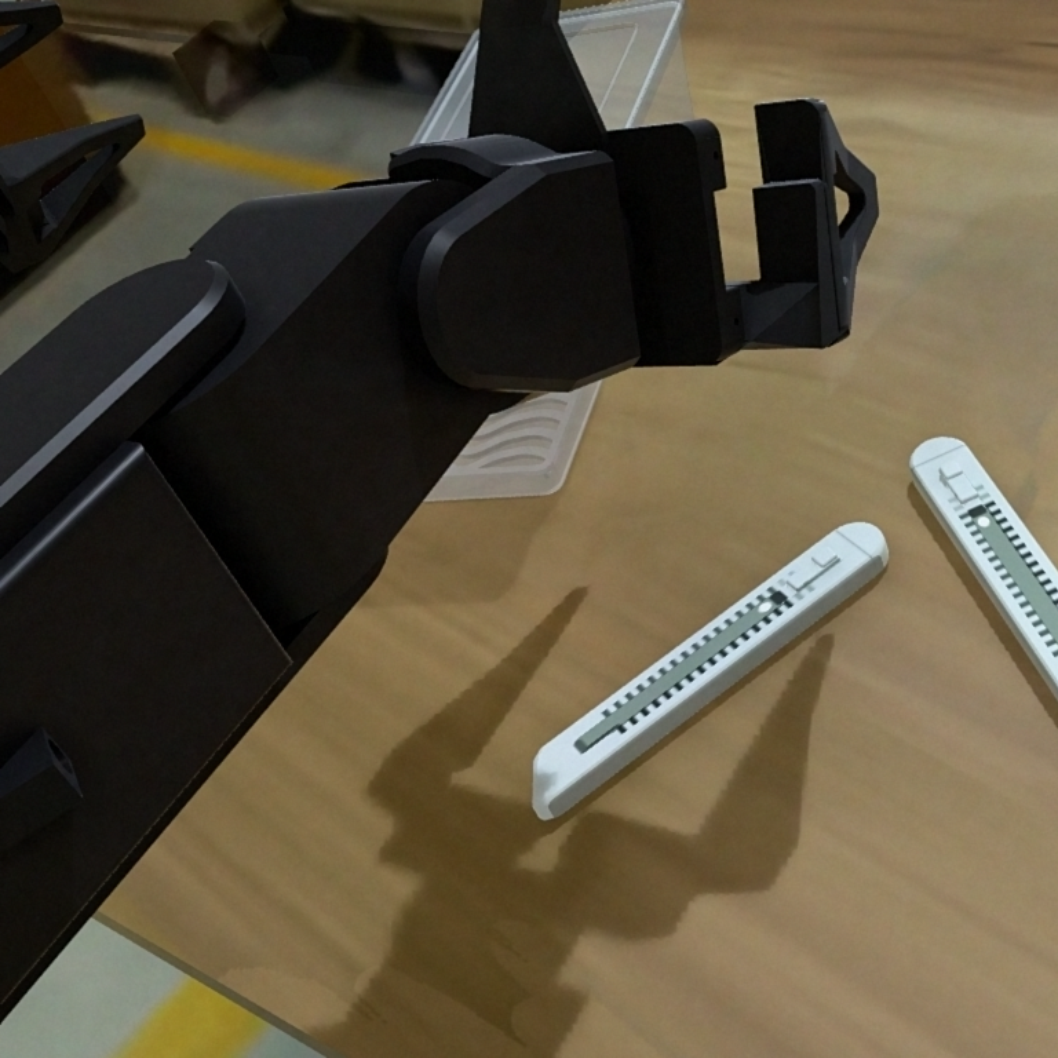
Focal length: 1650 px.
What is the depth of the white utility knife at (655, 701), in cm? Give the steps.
Physical span ≈ 15.1 cm
Edges: (533, 795), (880, 531)
Span in pixels = √((880 − 533)² + (795 − 531)²) = 436 px
Depth = focal length × physical span ÷ span in pixels = 1650 × 15.1 ÷ 436 = 57.1 cm
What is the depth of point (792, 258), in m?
0.453
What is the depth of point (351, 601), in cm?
37.2
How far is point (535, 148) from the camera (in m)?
0.429
